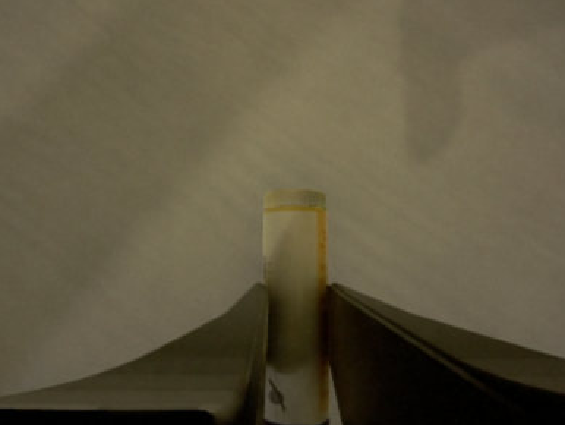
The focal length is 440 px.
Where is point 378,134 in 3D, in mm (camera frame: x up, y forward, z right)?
(33, 184, 40)

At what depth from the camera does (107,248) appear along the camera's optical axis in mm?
161

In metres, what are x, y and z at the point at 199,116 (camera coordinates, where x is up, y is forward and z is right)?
(0.039, 0.174, -0.034)

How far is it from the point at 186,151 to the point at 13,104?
0.069 metres

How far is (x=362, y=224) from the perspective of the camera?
0.177 m

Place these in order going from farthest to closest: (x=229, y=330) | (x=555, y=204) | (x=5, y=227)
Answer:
(x=555, y=204) > (x=5, y=227) > (x=229, y=330)

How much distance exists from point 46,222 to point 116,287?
3.6 centimetres

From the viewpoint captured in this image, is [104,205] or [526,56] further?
[526,56]

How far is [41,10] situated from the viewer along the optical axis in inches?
6.71

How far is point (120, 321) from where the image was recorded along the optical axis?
15.8 centimetres

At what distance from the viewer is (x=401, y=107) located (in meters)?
0.187

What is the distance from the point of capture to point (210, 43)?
17.9cm

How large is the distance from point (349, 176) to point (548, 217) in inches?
3.38

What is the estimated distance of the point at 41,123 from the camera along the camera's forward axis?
0.538 feet

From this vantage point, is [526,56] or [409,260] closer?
[409,260]

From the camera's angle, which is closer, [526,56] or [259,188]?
[259,188]

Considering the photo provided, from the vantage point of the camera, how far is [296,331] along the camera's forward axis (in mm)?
98

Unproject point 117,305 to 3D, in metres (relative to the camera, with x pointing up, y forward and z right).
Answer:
(-0.034, 0.158, -0.061)

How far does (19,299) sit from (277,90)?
0.418ft

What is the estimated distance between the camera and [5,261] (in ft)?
0.507

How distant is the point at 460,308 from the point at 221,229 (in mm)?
99

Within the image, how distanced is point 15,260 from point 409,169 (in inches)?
6.19

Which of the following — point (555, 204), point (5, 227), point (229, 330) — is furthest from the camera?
point (555, 204)
